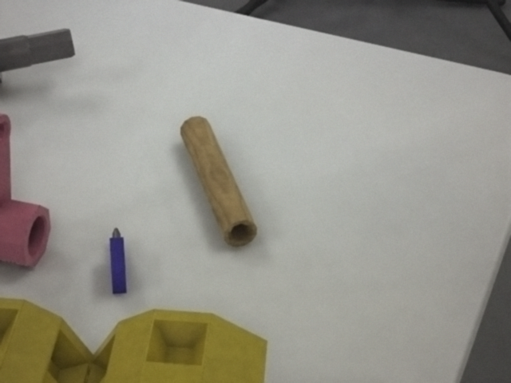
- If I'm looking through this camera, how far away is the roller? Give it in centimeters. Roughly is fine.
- approx. 62 cm
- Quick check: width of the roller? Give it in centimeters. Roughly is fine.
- approx. 2 cm
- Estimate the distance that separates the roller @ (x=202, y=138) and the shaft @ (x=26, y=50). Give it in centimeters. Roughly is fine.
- approx. 13 cm
